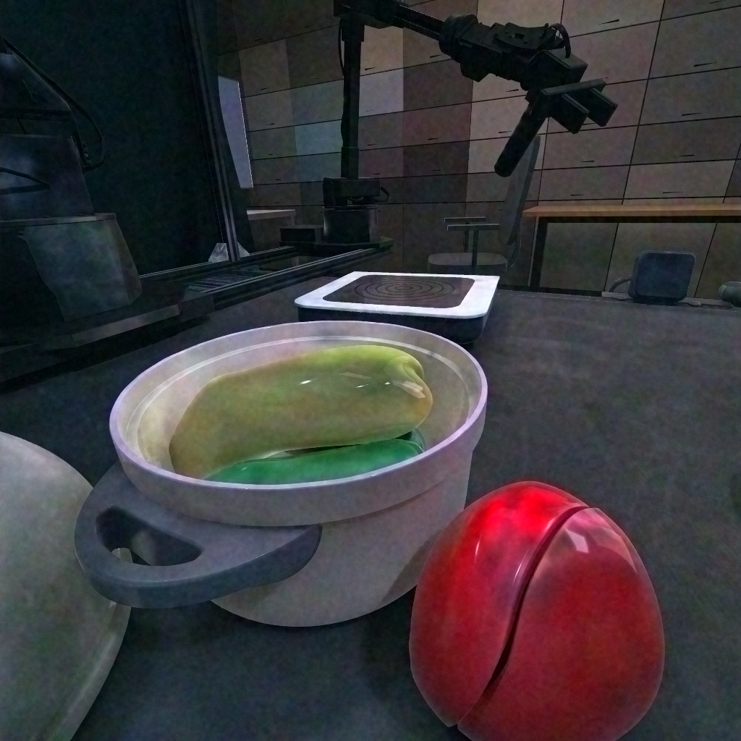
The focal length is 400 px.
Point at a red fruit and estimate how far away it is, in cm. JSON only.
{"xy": [518, 634], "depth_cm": 6.7}
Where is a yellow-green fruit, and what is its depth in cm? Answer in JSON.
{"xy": [334, 378], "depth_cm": 11.6}
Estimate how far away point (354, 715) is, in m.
0.094
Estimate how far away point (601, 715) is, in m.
0.066
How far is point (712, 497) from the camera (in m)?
0.154
